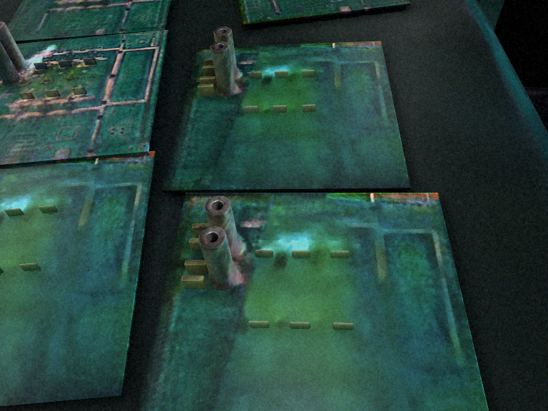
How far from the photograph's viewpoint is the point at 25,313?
7.41 inches

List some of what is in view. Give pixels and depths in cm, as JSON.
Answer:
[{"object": "board", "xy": [353, 125], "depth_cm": 24.8}]

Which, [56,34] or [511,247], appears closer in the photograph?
[511,247]

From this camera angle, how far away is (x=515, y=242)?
0.201 m

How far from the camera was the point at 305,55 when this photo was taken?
0.293m

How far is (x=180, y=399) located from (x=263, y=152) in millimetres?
127

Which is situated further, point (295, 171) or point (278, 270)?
point (295, 171)

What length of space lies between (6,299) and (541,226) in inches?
9.35

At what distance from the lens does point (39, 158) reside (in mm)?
243

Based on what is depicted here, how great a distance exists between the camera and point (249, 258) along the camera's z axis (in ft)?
0.652

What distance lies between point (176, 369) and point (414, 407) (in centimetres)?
8.7

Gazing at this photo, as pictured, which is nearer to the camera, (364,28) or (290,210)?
(290,210)

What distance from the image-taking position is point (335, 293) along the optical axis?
0.609ft

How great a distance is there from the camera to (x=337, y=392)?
0.161m

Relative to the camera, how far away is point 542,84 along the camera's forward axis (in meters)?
0.868

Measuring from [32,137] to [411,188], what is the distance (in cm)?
20.8

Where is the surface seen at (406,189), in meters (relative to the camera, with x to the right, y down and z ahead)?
(0.064, -0.008, 0.220)

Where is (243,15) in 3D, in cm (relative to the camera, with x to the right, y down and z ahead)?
(-2.2, -13.8, 32.9)
